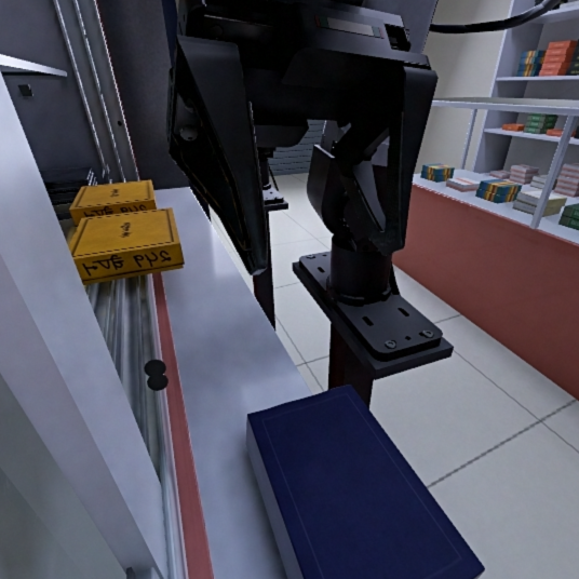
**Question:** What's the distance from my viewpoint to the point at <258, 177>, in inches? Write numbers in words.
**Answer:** Five inches

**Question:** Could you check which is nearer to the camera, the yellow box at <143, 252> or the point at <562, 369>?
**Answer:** The yellow box at <143, 252>

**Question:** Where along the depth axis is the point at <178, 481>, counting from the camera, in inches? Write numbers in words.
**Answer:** Eight inches

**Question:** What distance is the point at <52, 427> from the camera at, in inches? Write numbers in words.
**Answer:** Three inches

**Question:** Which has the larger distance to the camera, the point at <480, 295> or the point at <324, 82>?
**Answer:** The point at <480, 295>

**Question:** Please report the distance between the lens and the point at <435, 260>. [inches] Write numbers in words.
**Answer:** Sixty-eight inches

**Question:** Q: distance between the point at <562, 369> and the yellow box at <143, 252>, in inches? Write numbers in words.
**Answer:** Fifty-eight inches

